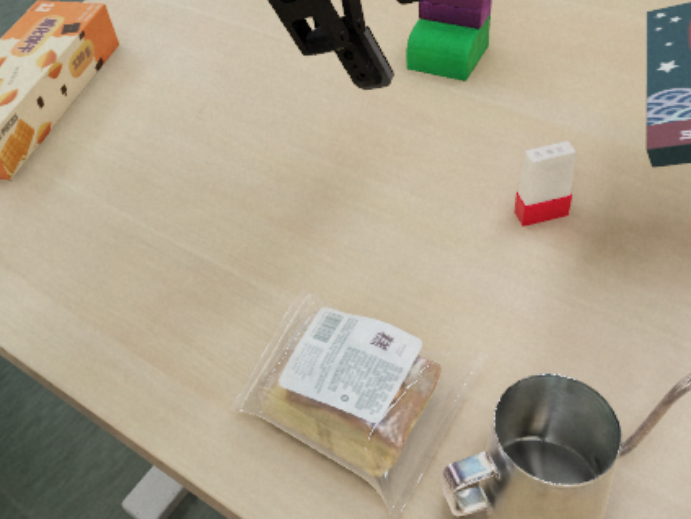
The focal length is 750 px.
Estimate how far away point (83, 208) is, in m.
0.668
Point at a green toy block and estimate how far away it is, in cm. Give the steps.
Pixel: (460, 54)
Edge pixels: (405, 48), (486, 48)
Apparent size = 486 - 405 = 81 px
Actual size ≈ 8.2 cm
Distance from the camera = focal length * actual size / apparent size = 750 * 8.2 / 81 = 75.9 cm
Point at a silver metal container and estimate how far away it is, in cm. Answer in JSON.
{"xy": [577, 438], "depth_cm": 44.5}
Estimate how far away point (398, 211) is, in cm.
61.7
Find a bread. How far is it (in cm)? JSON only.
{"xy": [328, 385], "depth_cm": 45.1}
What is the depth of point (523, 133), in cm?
66.3
